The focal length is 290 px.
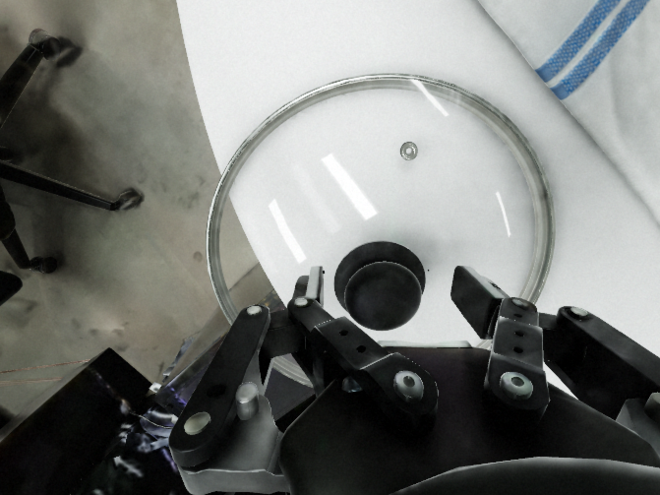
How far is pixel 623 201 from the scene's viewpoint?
7.90 inches

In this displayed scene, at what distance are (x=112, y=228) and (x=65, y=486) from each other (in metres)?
0.770

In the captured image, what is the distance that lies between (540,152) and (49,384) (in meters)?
1.785

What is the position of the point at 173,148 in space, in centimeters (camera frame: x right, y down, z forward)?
(-46.8, -29.0, 85.7)

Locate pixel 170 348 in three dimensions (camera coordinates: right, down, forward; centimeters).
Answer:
(-63.5, 40.8, 110.3)

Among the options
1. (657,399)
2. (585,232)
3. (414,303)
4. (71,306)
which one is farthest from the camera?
(71,306)

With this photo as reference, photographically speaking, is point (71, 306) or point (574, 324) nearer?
point (574, 324)

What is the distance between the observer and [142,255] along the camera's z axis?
3.189 ft

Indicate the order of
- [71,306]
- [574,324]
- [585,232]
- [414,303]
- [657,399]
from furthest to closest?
[71,306] > [585,232] > [414,303] > [574,324] > [657,399]

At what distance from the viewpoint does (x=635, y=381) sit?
8.1cm

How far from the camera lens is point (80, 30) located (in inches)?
30.07

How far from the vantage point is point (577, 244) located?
8.32 inches

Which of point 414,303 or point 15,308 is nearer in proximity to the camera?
point 414,303

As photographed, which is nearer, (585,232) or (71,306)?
(585,232)

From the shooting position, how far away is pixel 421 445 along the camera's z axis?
0.061m

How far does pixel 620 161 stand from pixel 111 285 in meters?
1.293

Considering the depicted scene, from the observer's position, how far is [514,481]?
0.032m

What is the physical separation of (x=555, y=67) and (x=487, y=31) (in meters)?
0.043

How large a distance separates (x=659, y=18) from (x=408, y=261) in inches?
7.37

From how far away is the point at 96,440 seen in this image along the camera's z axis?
0.897 metres

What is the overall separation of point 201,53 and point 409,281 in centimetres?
18.3

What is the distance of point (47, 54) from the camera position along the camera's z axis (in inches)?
29.41

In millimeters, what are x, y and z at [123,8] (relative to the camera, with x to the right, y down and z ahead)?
(-529, -604, 749)
